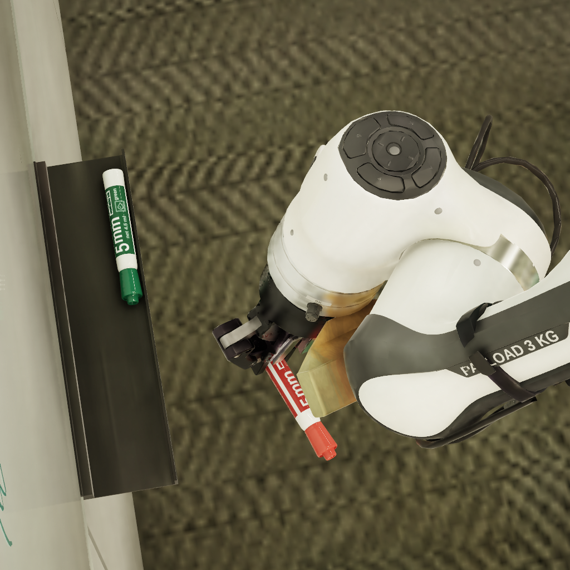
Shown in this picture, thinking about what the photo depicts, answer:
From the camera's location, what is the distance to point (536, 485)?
250.7 cm

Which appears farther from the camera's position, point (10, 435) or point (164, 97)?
point (164, 97)

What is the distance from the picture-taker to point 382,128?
126.8 cm

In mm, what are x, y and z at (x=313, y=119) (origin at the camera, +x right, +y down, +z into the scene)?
(39, -232, 2697)

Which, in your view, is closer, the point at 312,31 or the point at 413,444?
the point at 413,444

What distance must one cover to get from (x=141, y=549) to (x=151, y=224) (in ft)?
1.493

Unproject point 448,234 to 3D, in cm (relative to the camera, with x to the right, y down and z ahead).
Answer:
(10.9, -3.4, 128.2)

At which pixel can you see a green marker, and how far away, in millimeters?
[118, 217], 1660 millimeters

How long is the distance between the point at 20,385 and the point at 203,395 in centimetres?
140.8

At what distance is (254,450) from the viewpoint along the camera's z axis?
8.291 ft

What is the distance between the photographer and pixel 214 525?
8.176 ft

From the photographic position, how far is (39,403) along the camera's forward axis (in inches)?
49.51

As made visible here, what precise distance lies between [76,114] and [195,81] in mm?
175

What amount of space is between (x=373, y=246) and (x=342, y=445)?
1.262 metres

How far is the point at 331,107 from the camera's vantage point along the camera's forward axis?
8.870ft

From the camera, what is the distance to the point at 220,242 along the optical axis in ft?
8.636

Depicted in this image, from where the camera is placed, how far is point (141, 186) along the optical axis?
2.663 meters

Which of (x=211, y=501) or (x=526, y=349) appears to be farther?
(x=211, y=501)
